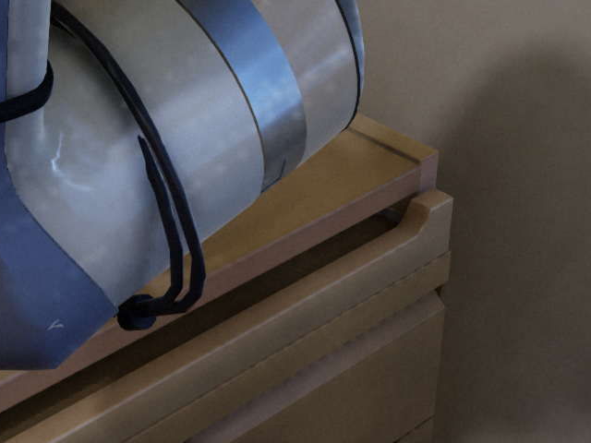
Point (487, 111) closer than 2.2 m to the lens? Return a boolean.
true
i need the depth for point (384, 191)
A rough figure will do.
0.80 m
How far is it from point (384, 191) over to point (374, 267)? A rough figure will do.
0.05 m
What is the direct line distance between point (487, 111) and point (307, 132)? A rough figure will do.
0.53 m
